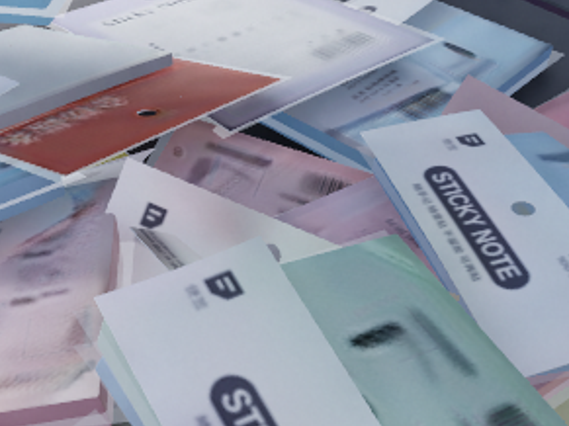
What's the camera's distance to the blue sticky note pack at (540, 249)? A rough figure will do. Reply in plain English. Looking through the camera, the blue sticky note pack at (540, 249) is about 20 centimetres away.
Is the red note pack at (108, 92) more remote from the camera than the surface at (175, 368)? Yes
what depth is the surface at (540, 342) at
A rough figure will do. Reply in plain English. Seen from the camera, the surface at (540, 342) lies at a depth of 18 centimetres.
